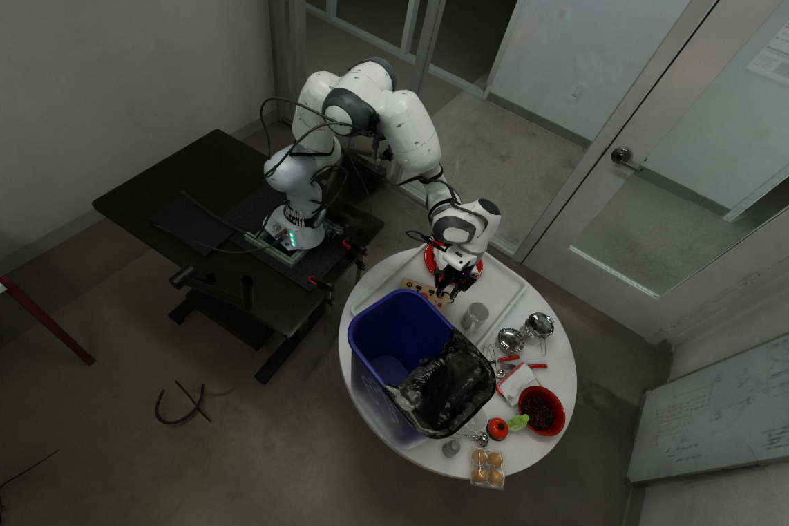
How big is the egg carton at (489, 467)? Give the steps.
True span ~ 10.1 cm
Edge pixels: (469, 467), (504, 467)
Apparent span = 504 - 469 = 35 px
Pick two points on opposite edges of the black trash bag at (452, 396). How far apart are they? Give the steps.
True span ~ 18.7 cm
Edge pixels: (420, 359), (471, 418)
Apparent span = sqrt((471 - 420)**2 + (418 - 359)**2) = 78 px
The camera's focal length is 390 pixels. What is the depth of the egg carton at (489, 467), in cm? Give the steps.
Distance from the camera = focal length * true span / apparent span = 390 * 10.1 / 35 = 112.5 cm
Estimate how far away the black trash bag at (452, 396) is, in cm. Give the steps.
Distance from the camera = focal length * true span / apparent span = 390 * 18.7 / 78 = 93.5 cm
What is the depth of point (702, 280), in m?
2.051
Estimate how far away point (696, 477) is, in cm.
163.9
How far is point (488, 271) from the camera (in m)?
1.682
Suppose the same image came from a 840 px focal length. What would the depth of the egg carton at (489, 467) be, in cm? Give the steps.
Distance from the camera = focal length * true span / apparent span = 840 * 10.1 / 35 = 242.4 cm
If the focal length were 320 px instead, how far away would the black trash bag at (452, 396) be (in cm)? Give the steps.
Distance from the camera = focal length * true span / apparent span = 320 * 18.7 / 78 = 76.7 cm
